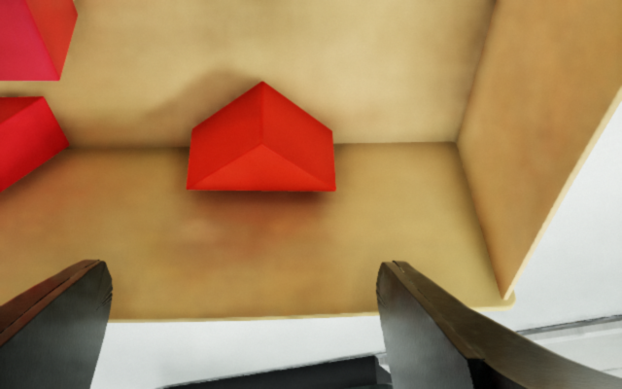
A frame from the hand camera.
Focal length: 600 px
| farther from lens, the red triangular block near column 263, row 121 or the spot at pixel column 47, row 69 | red triangular block near column 263, row 121 |
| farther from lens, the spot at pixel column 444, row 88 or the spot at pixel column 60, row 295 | spot at pixel column 444, row 88 |
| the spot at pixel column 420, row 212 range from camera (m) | 0.20 |
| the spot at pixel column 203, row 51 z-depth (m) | 0.18 |
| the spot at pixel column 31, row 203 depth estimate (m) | 0.20 |
